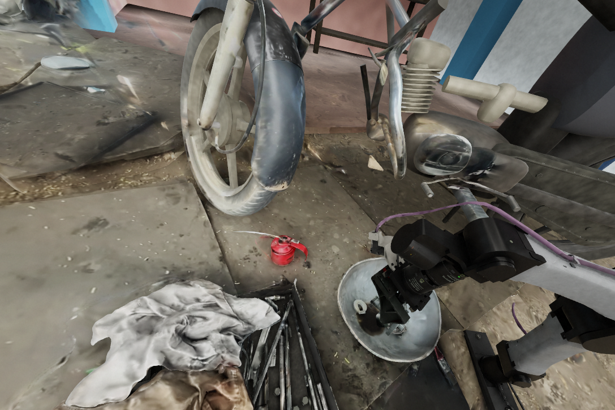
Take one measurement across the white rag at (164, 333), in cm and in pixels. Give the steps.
Real span ~ 17.7 cm
Edges: (152, 292), (175, 370)
Span in pixels = sqrt((175 - 152)**2 + (370 - 292)**2) = 81 px
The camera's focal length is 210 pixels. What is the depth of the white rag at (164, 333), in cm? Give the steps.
Depth = focal length * real span / span in pixels = 210 * 17.7 / 81 = 45.9 cm
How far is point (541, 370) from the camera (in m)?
0.469
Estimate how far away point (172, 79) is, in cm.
112.4
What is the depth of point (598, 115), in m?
0.444
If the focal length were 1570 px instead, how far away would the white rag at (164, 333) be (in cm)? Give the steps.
Depth = focal length * real span / span in pixels = 1570 * 17.7 / 81 = 343.1 cm
